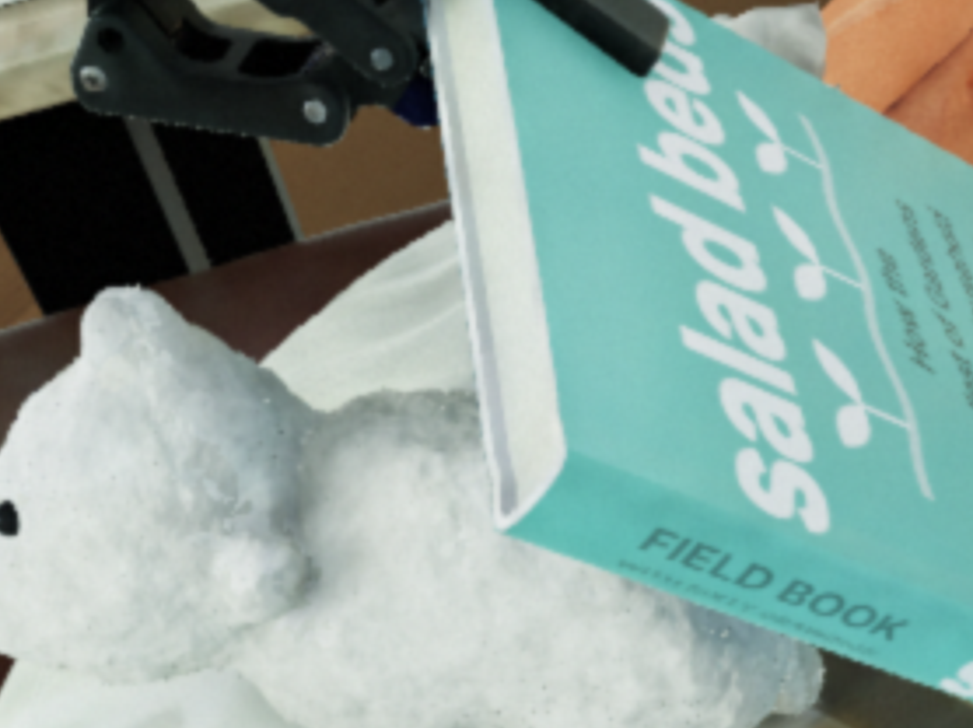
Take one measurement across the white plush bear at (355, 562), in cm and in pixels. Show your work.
True span ≈ 18.5 cm
Edges: (3, 447), (806, 710)
Apparent span = √((806 - 3)² + (710 - 447)²) = 845 px
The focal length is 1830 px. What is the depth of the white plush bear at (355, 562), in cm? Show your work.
Distance from the camera = focal length × true span / apparent span = 1830 × 18.5 / 845 = 40.1 cm
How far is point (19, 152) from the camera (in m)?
0.985
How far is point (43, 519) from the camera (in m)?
0.362
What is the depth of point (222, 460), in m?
0.358
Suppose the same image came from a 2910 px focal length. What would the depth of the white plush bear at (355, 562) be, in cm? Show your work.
Distance from the camera = focal length × true span / apparent span = 2910 × 18.5 / 845 = 63.7 cm
